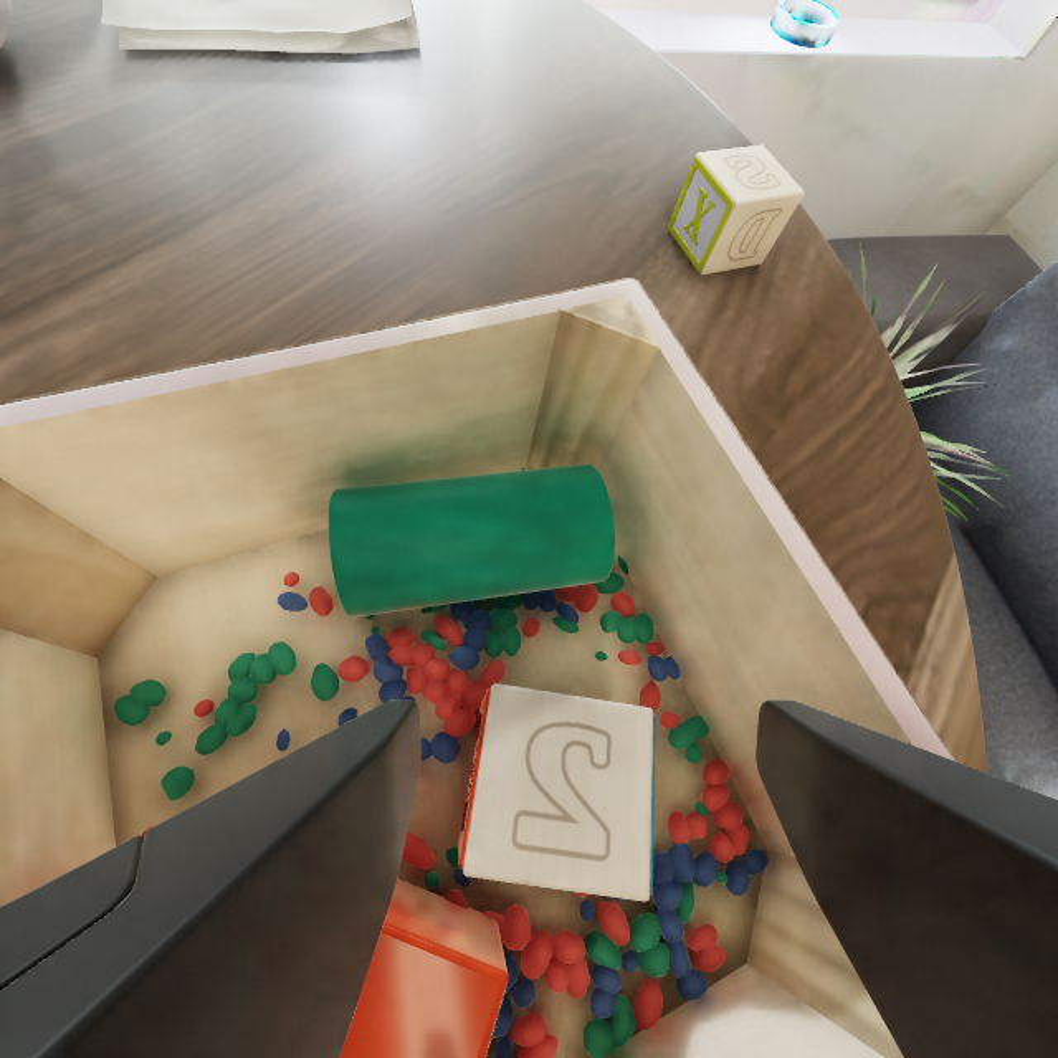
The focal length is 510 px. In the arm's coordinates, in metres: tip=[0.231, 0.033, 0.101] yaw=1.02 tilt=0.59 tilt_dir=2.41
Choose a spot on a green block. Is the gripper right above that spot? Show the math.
Green block: at (486, 559)
Spot straight below the gripper: (563, 742)
Offset right in the picture ≈ -0.014 m
Offset up in the picture ≈ 0.035 m
Picture right, in the arm's axes = (cos(yaw), sin(yaw)) = (cos(1.02), sin(1.02)) = (0.523, 0.852)
Picture up, in the arm's axes = (-sin(yaw), cos(yaw)) = (-0.852, 0.523)
Move = offset right * picture right + offset up * picture up = -0.014 * (0.523, 0.852) + 0.035 * (-0.852, 0.523) = (-0.037, 0.006) m
Target = tip + move = (0.231, 0.033) + (-0.037, 0.006) = (0.194, 0.039) m
Distance to move = sqrt((-0.037)^2 + 0.006^2) = 0.037 m
Lined up (within 0.02 m)? 0.037 >= 0.02, so no
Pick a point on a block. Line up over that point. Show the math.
Block: at (592, 776)
Spot straight below the gripper: (563, 742)
Offset right in the picture ≈ 0.005 m
Offset up in the picture ≈ -0.005 m
Picture right, in the arm's axes = (cos(yaw), sin(yaw)) = (cos(1.02), sin(1.02)) = (0.523, 0.852)
Picture up, in the arm's axes = (-sin(yaw), cos(yaw)) = (-0.852, 0.523)
Move = offset right * picture right + offset up * picture up = 0.005 * (0.523, 0.852) + (-0.005) * (-0.852, 0.523) = (0.007, 0.002) m
Target = tip + move = (0.231, 0.033) + (0.007, 0.002) = (0.238, 0.035) m
Distance to move = sqrt(0.007^2 + 0.002^2) = 0.007 m
Lined up before moving (within 0.02 m)? 0.007 < 0.02, so yes
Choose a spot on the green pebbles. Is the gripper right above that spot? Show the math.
Green pebbles: at (138, 701)
Spot straight below the gripper: (563, 742)
Offset right in the picture ≈ -0.086 m
Offset up in the picture ≈ 0.008 m
Picture right, in the arm's axes = (cos(yaw), sin(yaw)) = (cos(1.02), sin(1.02)) = (0.523, 0.852)
Picture up, in the arm's axes = (-sin(yaw), cos(yaw)) = (-0.852, 0.523)
Move = offset right * picture right + offset up * picture up = -0.086 * (0.523, 0.852) + 0.008 * (-0.852, 0.523) = (-0.052, -0.069) m
Target = tip + move = (0.231, 0.033) + (-0.052, -0.069) = (0.179, -0.036) m
Distance to move = sqrt((-0.052)^2 + (-0.069)^2) = 0.086 m
Lined up (within 0.02 m)? 0.086 >= 0.02, so no
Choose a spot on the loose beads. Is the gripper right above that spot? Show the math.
Loose beads: at (647, 1002)
Spot straight below the gripper: (563, 742)
Offset right in the picture ≈ 0.019 m
Offset up in the picture ≈ -0.045 m
Picture right, in the arm's axes = (cos(yaw), sin(yaw)) = (cos(1.02), sin(1.02)) = (0.523, 0.852)
Picture up, in the arm's axes = (-sin(yaw), cos(yaw)) = (-0.852, 0.523)
Move = offset right * picture right + offset up * picture up = 0.019 * (0.523, 0.852) + (-0.045) * (-0.852, 0.523) = (0.048, -0.007) m
Target = tip + move = (0.231, 0.033) + (0.048, -0.007) = (0.279, 0.026) m
Distance to move = sqrt(0.048^2 + (-0.007)^2) = 0.049 m
Lined up (within 0.02 m)? 0.049 >= 0.02, so no
